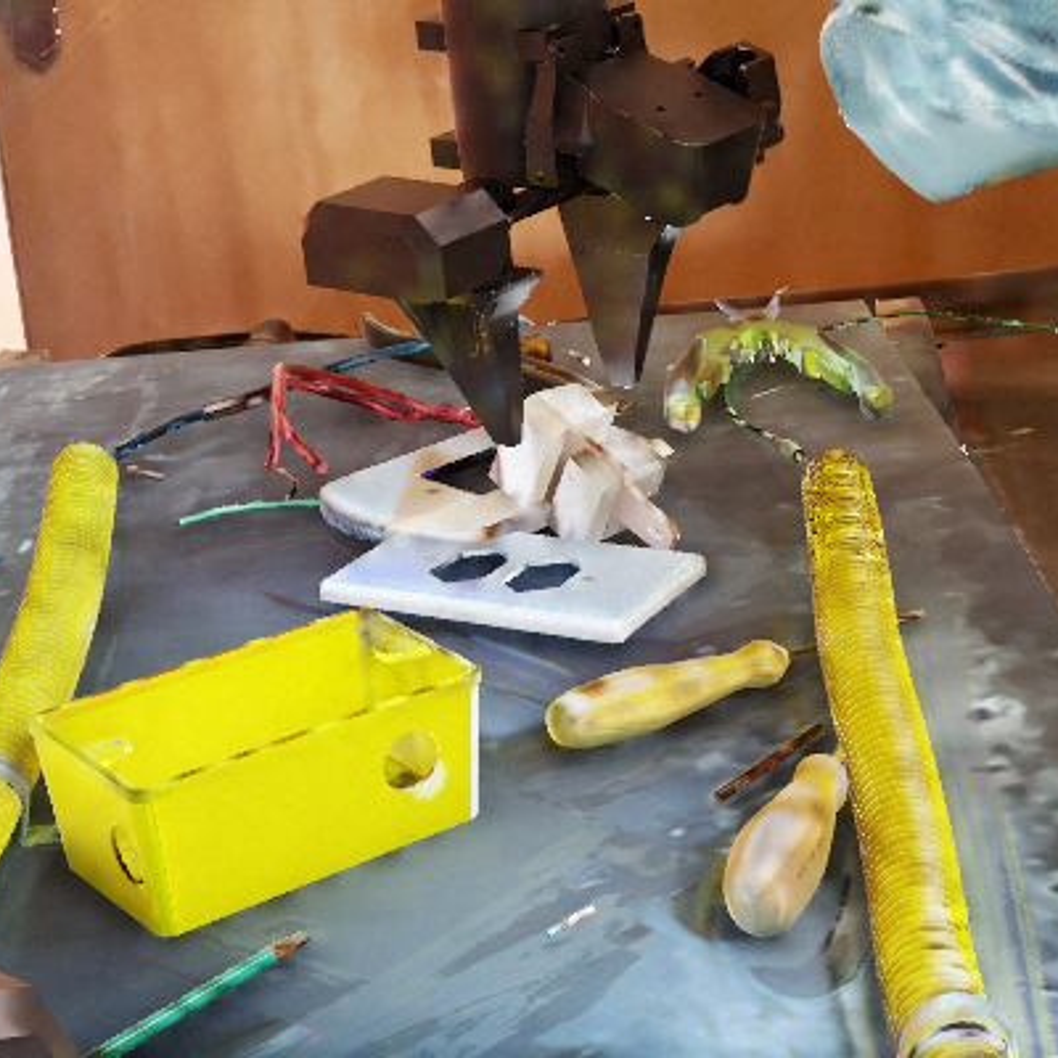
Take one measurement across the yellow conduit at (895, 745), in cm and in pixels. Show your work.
True span ~ 2.4 cm
Edge pixels: (844, 756), (927, 739)
Span in pixels = sqrt((927 - 844)**2 + (756 - 739)**2) = 85 px
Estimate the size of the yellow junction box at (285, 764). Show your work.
True span ~ 12.1 cm
Edge pixels: (61, 839), (478, 700)
Span in pixels = sqrt((478 - 61)**2 + (839 - 700)**2) = 440 px
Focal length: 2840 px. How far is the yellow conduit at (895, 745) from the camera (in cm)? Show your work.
Distance = focal length * true span / span in pixels = 2840 * 2.4 / 85 = 80.2 cm
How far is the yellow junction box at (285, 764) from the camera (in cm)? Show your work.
Distance = focal length * true span / span in pixels = 2840 * 12.1 / 440 = 78.1 cm
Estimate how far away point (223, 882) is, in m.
0.77
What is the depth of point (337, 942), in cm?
75.5
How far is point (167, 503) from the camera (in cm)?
107.4
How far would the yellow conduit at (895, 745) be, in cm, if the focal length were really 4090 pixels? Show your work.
Distance = focal length * true span / span in pixels = 4090 * 2.4 / 85 = 115.5 cm
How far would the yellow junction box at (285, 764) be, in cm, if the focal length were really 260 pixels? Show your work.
Distance = focal length * true span / span in pixels = 260 * 12.1 / 440 = 7.2 cm
